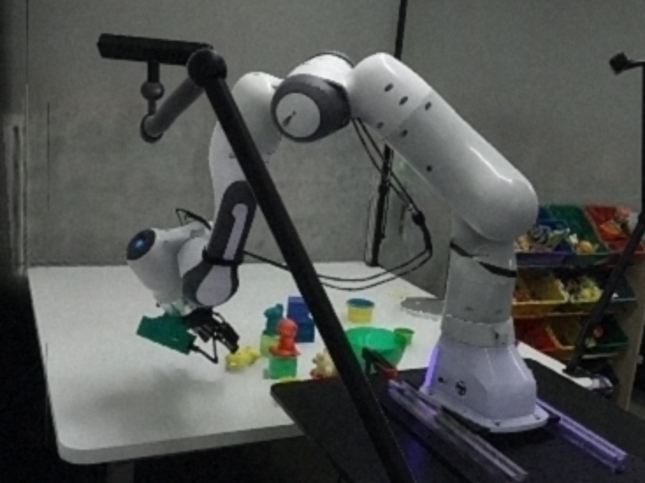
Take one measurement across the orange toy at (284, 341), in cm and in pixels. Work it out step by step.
Physical size ≈ 7.7 cm
Opposite edges: (284, 320), (284, 356)
Size in the image = 356 - 320 = 36 px
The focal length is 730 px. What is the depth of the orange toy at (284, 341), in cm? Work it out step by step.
Distance = focal length × physical size / size in the image = 730 × 7.7 / 36 = 156.1 cm
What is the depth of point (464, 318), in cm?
117.6
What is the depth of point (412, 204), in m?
1.129
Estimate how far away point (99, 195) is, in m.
2.309
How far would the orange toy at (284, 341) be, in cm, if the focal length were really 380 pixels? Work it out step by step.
Distance = focal length × physical size / size in the image = 380 × 7.7 / 36 = 81.3 cm
